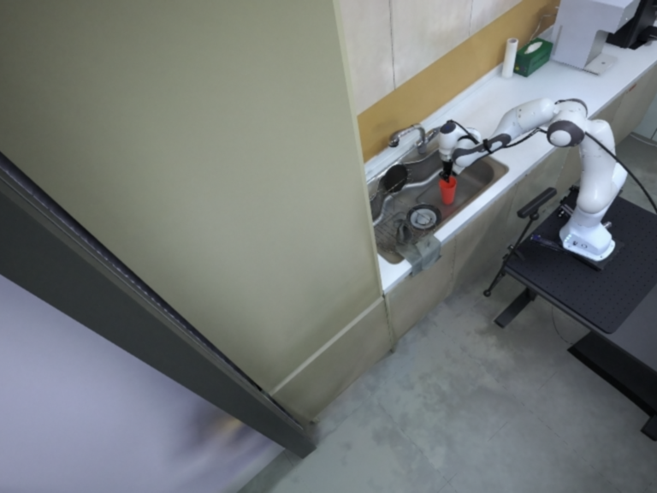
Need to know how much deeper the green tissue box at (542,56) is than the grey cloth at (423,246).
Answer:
0.52 m
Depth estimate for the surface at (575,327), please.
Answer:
2.46 m
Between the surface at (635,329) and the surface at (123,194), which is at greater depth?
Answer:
the surface at (635,329)
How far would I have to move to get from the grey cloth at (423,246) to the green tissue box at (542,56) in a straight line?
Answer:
1.50 m
